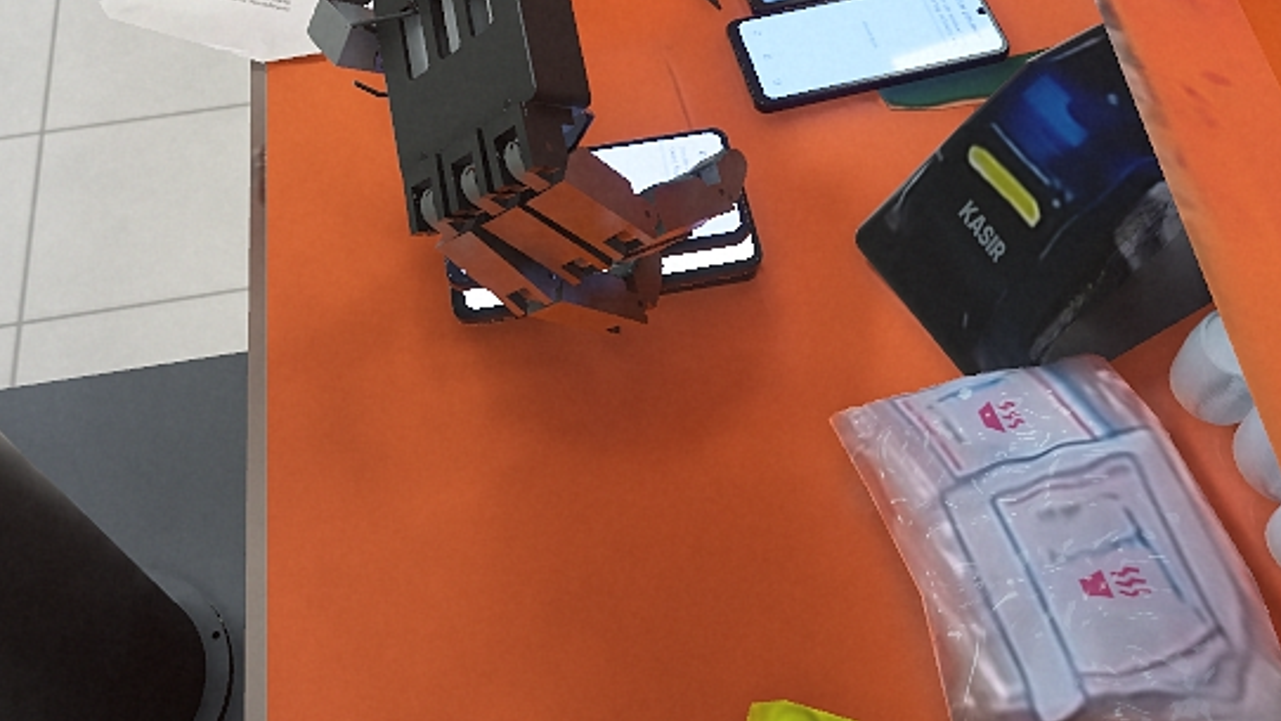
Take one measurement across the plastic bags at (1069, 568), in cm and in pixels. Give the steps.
Physical span ≈ 15.0 cm
Edge pixels: (928, 625), (1214, 510)
Span in pixels = √((1214 - 928)² + (625 - 510)²) = 308 px
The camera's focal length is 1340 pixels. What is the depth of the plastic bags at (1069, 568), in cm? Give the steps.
Distance = focal length × physical span / span in pixels = 1340 × 15.0 / 308 = 65.3 cm
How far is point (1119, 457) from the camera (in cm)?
64.3
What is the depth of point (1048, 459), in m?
0.64
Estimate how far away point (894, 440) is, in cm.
65.2
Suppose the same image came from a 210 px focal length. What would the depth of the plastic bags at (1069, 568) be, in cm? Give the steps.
Distance = focal length × physical span / span in pixels = 210 × 15.0 / 308 = 10.2 cm
